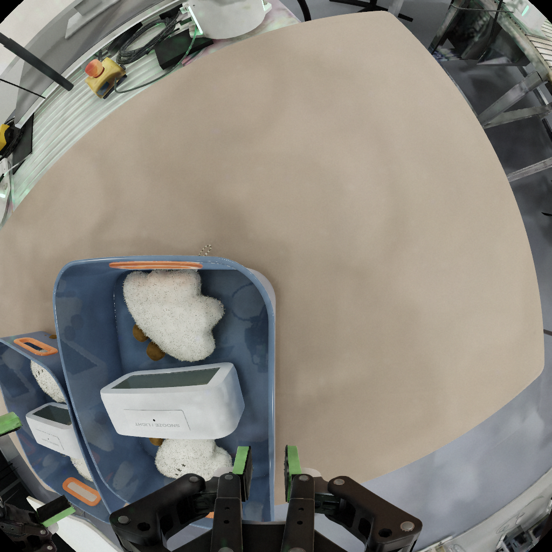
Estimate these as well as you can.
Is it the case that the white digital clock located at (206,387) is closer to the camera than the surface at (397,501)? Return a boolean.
true

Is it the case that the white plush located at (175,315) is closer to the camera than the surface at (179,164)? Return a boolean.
true

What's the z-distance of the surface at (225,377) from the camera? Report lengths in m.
0.201 meters

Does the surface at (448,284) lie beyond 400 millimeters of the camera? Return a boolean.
false

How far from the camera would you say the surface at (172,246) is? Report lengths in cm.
25.5 centimeters

